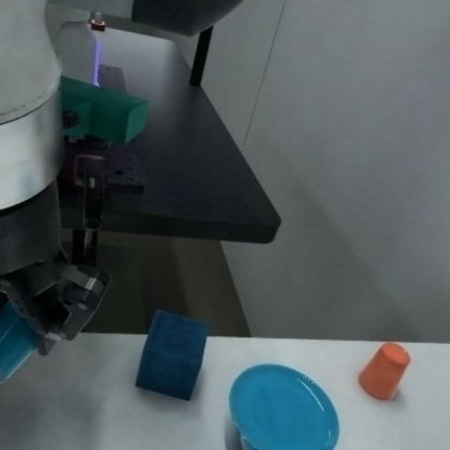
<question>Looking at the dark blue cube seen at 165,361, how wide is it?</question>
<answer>That'd be about 2.1 inches.</answer>
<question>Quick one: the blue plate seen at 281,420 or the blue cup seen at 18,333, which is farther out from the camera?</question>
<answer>The blue plate is the farther one.</answer>
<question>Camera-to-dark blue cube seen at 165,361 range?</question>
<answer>About 16.7 inches from the camera.</answer>
